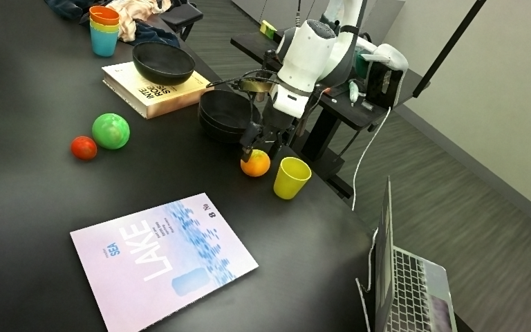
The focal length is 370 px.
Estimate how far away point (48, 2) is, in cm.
119.9
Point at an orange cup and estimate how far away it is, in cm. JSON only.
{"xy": [103, 19], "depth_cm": 100.1}
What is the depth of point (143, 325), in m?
0.571
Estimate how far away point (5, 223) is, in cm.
62.8
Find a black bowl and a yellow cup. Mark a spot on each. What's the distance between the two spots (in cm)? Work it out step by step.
Black bowl: at (178, 63), depth ≈ 107.5 cm
Yellow cup: at (294, 169), depth ≈ 91.9 cm
Gap across the image ≈ 44.8 cm
Depth gap = 107.5 - 91.9 = 15.6 cm
Straight-line distance = √(gap across the image² + depth gap²) = √(44.8² + 15.6²) = 47.4 cm
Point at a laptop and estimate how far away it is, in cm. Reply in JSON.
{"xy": [402, 288], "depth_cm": 80.5}
